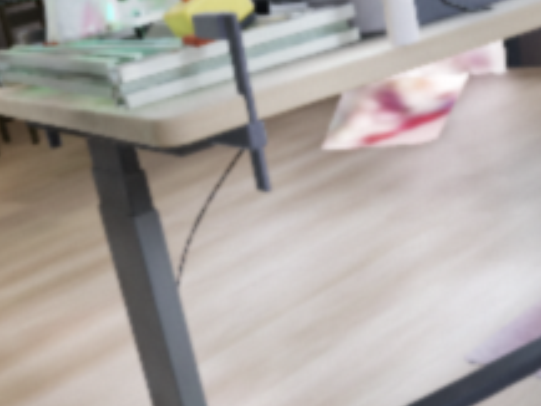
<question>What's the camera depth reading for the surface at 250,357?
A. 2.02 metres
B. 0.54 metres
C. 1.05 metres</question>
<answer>A</answer>
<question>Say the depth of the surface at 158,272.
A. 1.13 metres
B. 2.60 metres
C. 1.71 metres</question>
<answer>A</answer>
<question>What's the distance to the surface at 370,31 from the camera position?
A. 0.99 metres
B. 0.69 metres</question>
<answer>A</answer>
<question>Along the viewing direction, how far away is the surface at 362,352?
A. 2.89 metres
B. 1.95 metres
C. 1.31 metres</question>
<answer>B</answer>
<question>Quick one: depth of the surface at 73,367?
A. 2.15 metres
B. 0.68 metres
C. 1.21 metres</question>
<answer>A</answer>
